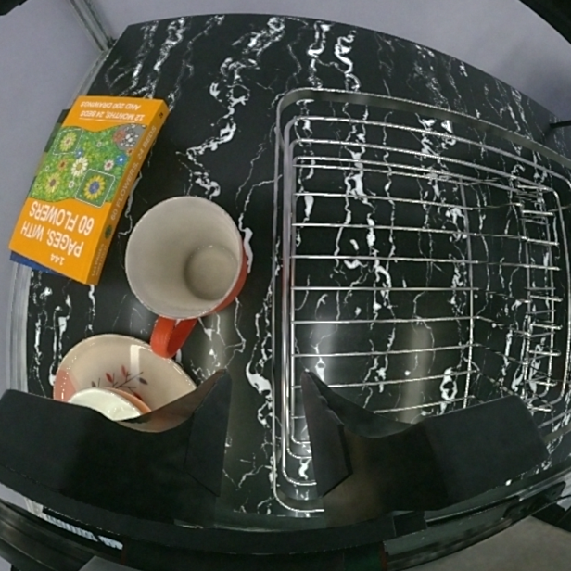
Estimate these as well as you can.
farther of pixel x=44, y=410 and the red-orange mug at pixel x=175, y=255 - The red-orange mug at pixel x=175, y=255.
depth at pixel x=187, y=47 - 29.4 cm.
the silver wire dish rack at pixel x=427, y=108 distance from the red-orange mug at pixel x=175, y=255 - 25.6 cm.
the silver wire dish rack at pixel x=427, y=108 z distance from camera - 18.1 cm.
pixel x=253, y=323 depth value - 27.5 cm.
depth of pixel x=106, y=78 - 28.6 cm.
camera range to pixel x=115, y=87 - 28.6 cm.
